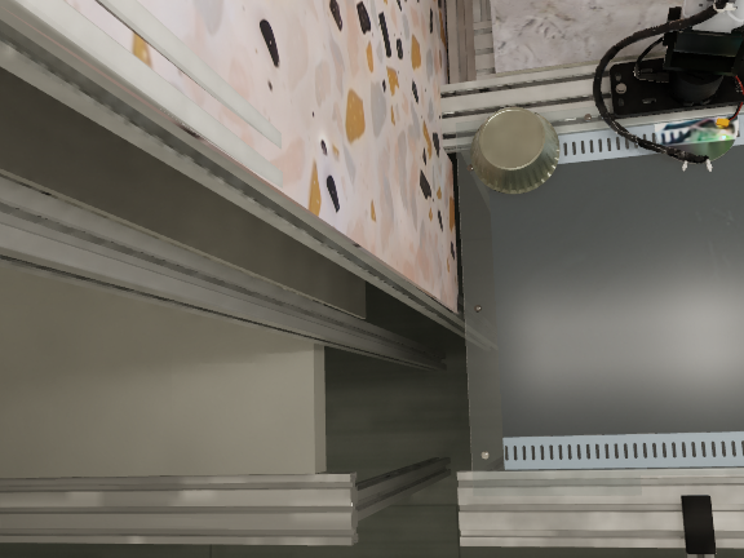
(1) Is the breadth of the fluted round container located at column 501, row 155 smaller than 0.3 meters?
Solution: yes
